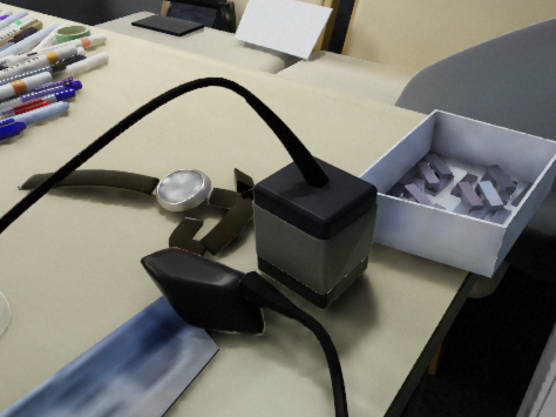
What would a ruler say the black angular block @ [184, 281] is, lengthwise (inches)?
2.6 in
Width of the black angular block @ [184, 281] please. Report lengths in inches.
1.4 in
How far from the camera would you say the black angular block @ [184, 281] is (inches)?
10.7 in
How far does the camera sit from the flat blue strip @ [79, 407] (inches)?
9.4 in
